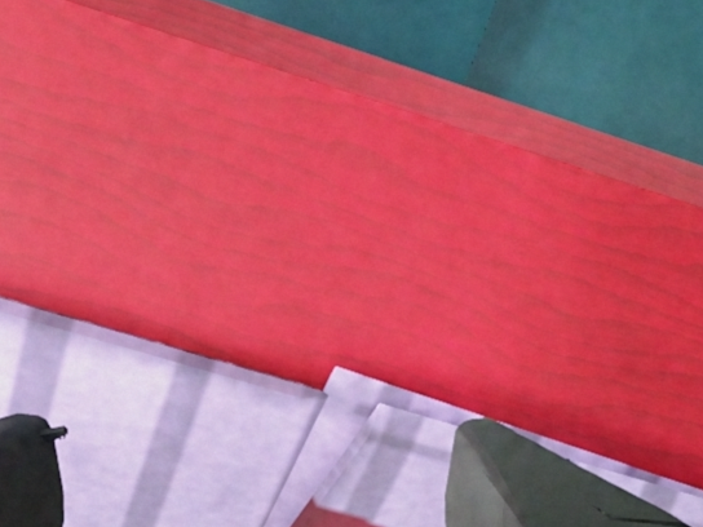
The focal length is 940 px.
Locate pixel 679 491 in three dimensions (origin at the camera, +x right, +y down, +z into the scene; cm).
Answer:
(6.2, 4.3, 17.7)

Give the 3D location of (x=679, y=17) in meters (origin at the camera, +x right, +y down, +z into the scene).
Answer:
(0.076, -0.057, 0.219)

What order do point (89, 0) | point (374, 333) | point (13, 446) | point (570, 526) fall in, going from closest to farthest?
point (570, 526), point (13, 446), point (89, 0), point (374, 333)

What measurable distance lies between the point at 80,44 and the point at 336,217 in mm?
47

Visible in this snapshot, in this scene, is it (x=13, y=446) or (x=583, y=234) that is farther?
(x=583, y=234)

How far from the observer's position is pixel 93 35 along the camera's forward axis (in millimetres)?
138

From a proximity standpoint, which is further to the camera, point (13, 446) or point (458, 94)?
point (458, 94)

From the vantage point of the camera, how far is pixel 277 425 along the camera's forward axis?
0.563ft

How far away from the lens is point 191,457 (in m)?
0.176

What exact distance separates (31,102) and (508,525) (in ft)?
0.351

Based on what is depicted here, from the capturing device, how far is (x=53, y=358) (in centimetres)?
16.4

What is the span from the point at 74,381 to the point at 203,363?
23 millimetres

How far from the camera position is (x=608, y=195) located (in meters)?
0.151

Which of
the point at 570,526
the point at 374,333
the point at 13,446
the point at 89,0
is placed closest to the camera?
the point at 570,526

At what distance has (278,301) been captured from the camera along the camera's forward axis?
6.40 inches

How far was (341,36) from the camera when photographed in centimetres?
22.2

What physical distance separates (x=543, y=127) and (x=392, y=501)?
7.4 centimetres

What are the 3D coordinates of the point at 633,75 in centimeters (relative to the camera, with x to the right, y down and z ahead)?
(6.8, -4.5, 22.6)

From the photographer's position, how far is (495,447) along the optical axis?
79mm

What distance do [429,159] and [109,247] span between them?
55 millimetres

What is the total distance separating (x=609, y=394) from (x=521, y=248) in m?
0.037

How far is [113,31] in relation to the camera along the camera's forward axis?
13.8 centimetres

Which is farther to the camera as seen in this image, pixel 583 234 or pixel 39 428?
pixel 583 234
